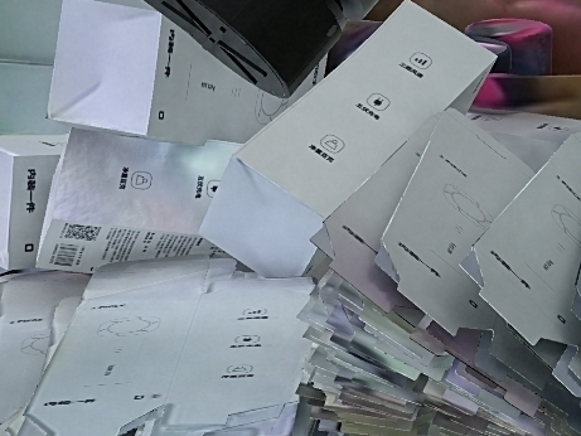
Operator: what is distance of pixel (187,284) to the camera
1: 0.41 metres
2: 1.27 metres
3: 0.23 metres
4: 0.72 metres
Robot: 2
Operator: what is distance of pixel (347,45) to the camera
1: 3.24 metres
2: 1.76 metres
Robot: 2
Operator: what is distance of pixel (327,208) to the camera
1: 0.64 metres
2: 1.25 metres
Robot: 2
